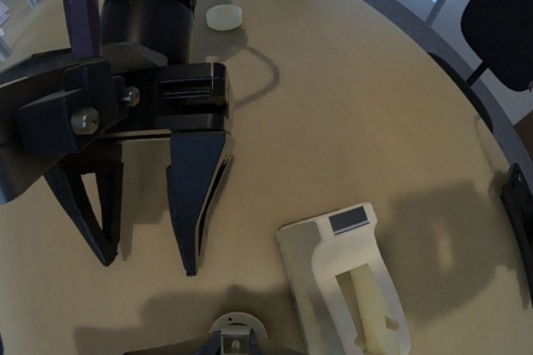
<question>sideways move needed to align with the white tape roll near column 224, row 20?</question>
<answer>2.0 cm to the left</answer>
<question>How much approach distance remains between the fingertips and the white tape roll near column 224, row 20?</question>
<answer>around 7.7 cm</answer>
